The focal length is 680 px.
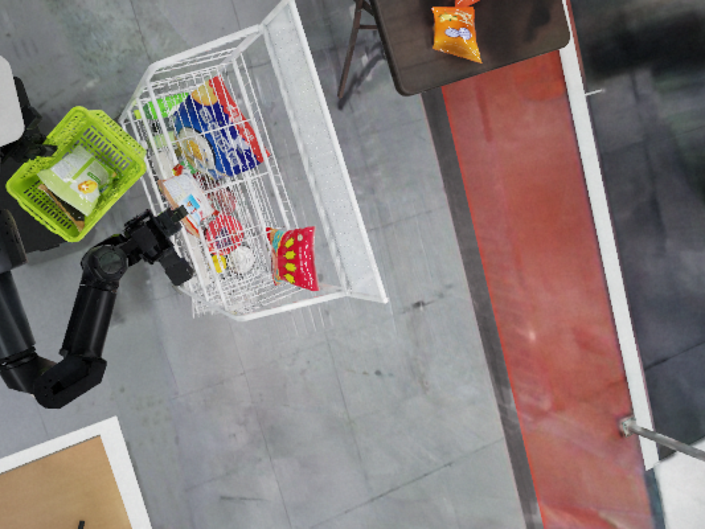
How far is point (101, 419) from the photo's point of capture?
2.705 meters

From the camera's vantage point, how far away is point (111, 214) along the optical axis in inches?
105.32

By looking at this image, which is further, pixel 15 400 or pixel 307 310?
pixel 307 310

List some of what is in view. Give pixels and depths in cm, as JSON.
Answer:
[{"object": "snack rack", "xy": [311, 126], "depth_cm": 157.2}, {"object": "green basket", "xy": [103, 204], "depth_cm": 204.8}, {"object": "red snack bag", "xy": [295, 246], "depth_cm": 185.6}]

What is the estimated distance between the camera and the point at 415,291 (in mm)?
3215

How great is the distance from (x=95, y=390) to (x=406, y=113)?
180.6cm

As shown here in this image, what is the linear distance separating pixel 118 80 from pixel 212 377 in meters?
1.264

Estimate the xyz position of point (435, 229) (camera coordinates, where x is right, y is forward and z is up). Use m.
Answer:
(0.395, 3.236, 0.166)

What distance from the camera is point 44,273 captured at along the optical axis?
102.11 inches

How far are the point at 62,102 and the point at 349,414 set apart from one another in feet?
5.872

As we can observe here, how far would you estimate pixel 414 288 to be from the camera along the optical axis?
3.212 meters

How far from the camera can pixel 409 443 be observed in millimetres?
3249

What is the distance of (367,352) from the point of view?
313.6cm

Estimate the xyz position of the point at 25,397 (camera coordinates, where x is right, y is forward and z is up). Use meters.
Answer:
(-1.257, 2.594, -0.512)

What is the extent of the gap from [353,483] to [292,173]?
56.83 inches

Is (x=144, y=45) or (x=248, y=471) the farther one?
(x=248, y=471)

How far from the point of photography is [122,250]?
1.352 m

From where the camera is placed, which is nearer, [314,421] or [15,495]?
[15,495]
